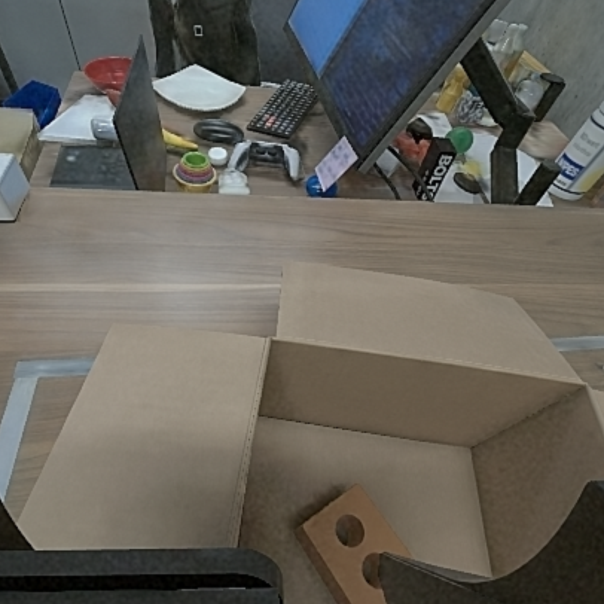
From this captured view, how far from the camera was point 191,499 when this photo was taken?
0.157 meters

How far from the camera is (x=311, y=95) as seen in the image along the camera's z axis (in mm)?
1155

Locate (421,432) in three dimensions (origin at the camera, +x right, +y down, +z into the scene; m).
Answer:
(0.105, 0.119, 0.315)

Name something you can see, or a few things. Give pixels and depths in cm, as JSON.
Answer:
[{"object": "nested cups", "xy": [201, 180], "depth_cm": 74.4}, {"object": "white plate", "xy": [189, 87], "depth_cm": 108.0}, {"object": "laptop", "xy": [133, 170], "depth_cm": 55.7}]

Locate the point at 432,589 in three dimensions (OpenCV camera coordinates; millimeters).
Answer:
(34, 77, 89)

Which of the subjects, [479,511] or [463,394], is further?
[479,511]

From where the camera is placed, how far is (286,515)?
267 mm

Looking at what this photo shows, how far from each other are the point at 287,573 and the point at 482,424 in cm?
19.2

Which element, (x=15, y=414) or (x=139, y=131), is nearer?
(x=15, y=414)

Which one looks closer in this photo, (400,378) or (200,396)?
(200,396)

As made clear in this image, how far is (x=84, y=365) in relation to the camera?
0.328 metres

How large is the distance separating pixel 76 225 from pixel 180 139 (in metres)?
0.517

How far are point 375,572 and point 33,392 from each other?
12.70 inches

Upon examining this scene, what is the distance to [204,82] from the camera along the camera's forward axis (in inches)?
43.39

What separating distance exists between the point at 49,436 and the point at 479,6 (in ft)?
2.273

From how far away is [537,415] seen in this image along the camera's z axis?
0.271 metres

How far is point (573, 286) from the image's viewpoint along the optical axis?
0.524 m

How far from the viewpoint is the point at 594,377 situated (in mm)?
426
